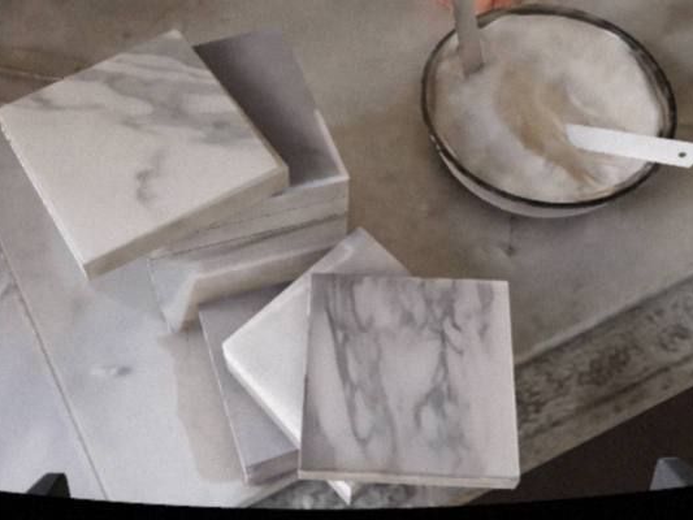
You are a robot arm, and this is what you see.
Assess if the veined marble tile at pixel (405, 365) is at a larger distance from the camera than the silver blade at pixel (626, 146). Yes or no?
No.
What distance separates the spot at pixel (515, 159) from the camera? Tell me briefly.
54.4 centimeters.
Who's farther from the camera here, the spot at pixel (63, 272) or the spot at pixel (499, 494)? Tell me briefly.
The spot at pixel (499, 494), by depth.
Compute the depth of the spot at pixel (215, 24) in camera coordinates. Tell me briefly.
Roughly 64.4 centimeters from the viewpoint.
Give the depth of the spot at pixel (157, 90) relative to the camera. Tell me briefly.
Around 45.1 centimeters.
Which one's nearer, the spot at pixel (581, 492) or the spot at pixel (33, 476)? Answer in a sentence.
It's the spot at pixel (33, 476).
